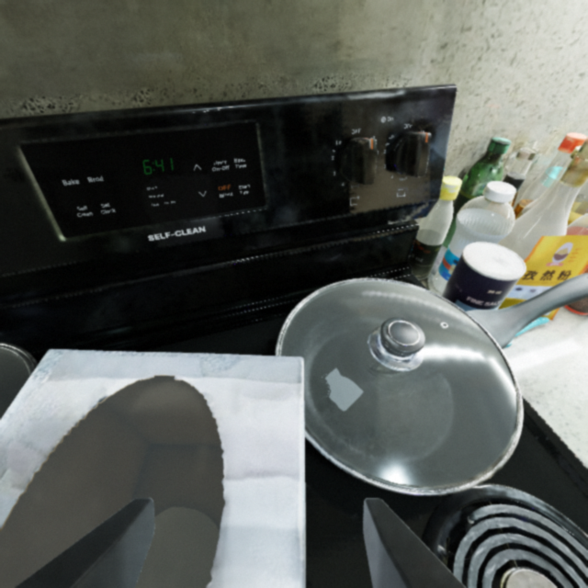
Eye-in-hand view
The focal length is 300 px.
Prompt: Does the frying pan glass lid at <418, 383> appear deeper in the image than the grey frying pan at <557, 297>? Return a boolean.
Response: False

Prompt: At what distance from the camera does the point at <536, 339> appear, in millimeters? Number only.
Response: 516

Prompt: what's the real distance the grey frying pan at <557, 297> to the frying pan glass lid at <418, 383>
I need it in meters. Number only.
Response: 0.25

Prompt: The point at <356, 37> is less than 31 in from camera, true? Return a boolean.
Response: True

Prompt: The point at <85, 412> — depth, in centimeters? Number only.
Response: 11

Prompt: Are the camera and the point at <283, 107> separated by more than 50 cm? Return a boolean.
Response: False

